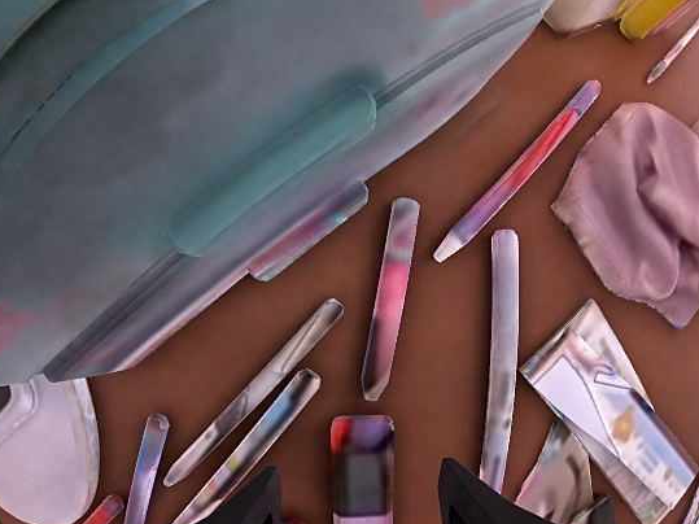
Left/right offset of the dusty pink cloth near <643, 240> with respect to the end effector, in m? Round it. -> right 0.14 meters
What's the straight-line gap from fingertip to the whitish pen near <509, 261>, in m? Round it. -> 0.10 meters
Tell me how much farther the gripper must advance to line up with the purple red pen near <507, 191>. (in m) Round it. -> 0.07 meters
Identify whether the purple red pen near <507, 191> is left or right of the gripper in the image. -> right
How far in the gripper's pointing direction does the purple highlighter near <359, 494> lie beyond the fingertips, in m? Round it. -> 0.02 meters
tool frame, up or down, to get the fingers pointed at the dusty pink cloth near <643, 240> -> up
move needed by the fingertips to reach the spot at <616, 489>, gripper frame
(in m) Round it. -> right 0.14 meters, down 0.07 meters, forward 0.02 meters
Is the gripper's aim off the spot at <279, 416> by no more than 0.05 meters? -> yes
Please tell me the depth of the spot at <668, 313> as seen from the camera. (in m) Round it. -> 0.14 meters
